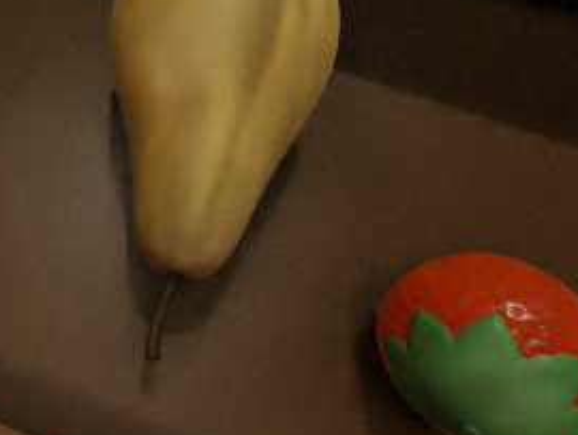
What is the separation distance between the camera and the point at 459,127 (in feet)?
0.589

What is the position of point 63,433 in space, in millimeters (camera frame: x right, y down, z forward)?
(-57, 54, 100)

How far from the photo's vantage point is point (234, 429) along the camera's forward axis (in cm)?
11.7

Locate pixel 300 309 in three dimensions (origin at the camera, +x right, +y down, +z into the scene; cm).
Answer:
(-0.1, 2.5, 13.4)

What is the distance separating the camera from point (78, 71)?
0.436 feet

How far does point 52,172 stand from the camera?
0.389ft

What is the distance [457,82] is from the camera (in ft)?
0.616

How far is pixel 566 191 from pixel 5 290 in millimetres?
183

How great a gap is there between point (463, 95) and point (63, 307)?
159 millimetres

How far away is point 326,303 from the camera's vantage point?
13.8 cm

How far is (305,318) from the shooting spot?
0.134m

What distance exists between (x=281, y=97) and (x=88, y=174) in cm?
6.4

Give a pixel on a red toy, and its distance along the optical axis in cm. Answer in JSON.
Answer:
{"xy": [450, 328], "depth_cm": 10.8}

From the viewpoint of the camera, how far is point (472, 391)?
105 millimetres
